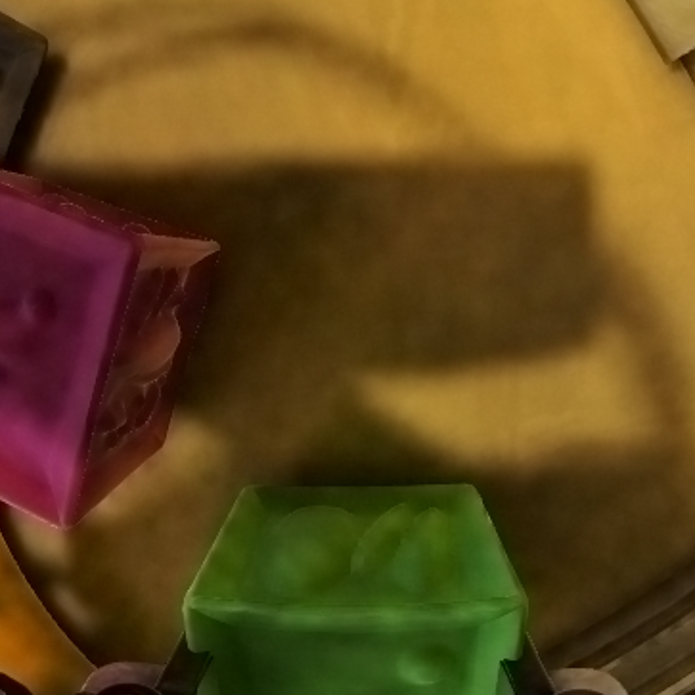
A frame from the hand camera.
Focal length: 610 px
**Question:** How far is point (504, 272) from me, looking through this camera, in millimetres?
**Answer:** 139 mm

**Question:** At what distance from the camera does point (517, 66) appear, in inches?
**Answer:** 5.1 in

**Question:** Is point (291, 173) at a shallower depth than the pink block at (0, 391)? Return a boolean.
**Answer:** false

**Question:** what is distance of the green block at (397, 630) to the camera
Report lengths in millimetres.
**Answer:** 92 mm

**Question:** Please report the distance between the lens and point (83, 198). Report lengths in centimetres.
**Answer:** 13.5 cm

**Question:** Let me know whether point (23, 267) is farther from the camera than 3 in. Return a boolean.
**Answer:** true

